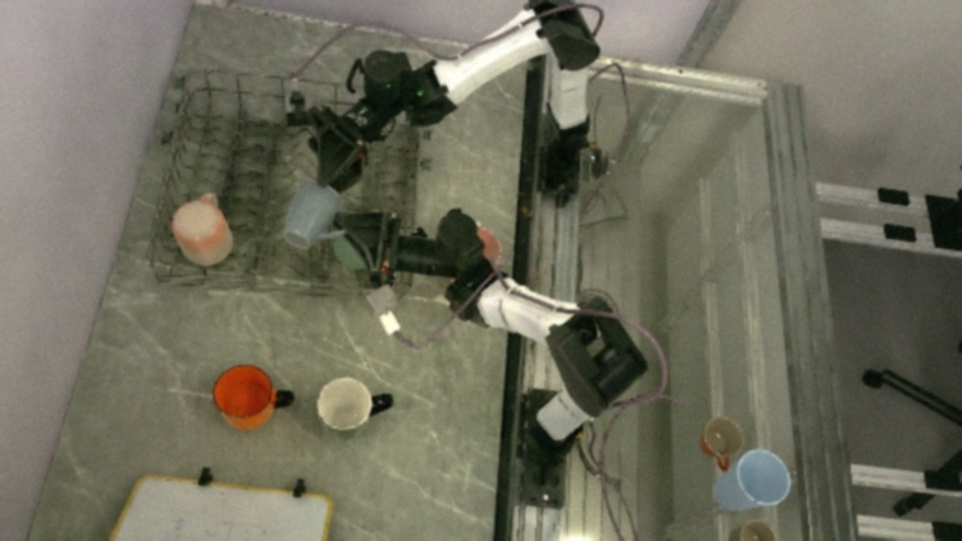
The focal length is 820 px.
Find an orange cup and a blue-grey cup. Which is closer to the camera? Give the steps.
Orange cup: at (253, 391), depth ≈ 136.9 cm
Blue-grey cup: at (305, 212), depth ≈ 121.1 cm
Depths: 121.1 < 136.9
Closer: blue-grey cup
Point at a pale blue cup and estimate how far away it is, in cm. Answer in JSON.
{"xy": [731, 492], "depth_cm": 133.6}
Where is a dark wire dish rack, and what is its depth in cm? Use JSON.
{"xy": [185, 108], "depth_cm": 151.3}
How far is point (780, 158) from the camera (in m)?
1.779
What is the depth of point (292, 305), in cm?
145.3
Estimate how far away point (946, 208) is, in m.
1.731
